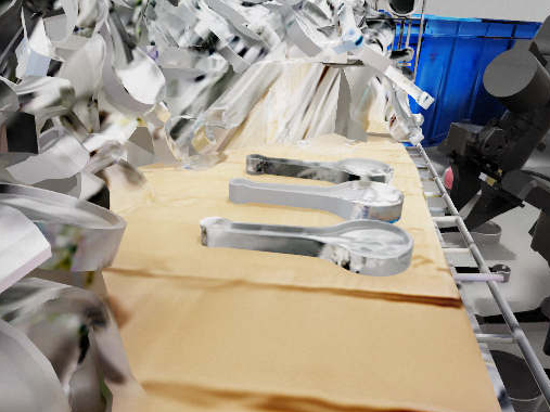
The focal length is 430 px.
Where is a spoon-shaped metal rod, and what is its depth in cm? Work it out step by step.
Pixel: (362, 200)
Edges: (228, 193), (403, 203)
Apparent span = √((403 − 228)² + (203 − 193)²) = 175 px
Real span ≈ 14.0 cm
Distance = focal length × real span ÷ apparent span = 430 × 14.0 ÷ 175 = 34.4 cm
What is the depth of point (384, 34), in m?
0.704
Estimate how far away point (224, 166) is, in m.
0.441
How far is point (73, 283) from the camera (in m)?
0.173
